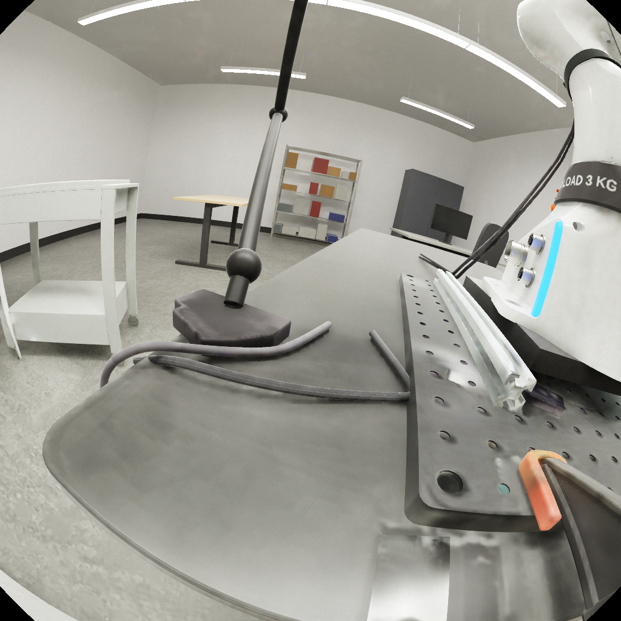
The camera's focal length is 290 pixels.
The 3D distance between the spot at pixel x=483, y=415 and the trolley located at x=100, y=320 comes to 1463mm.
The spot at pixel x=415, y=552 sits 65mm from the camera.
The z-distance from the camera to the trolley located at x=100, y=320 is 1105mm.
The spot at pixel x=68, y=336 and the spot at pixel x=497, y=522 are 1616mm apart.
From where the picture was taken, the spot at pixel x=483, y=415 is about 119mm away.
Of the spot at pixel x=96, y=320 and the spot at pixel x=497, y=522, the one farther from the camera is the spot at pixel x=96, y=320.
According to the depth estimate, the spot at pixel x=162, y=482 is 75mm from the camera.
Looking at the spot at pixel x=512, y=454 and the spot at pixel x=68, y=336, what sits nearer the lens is the spot at pixel x=512, y=454.
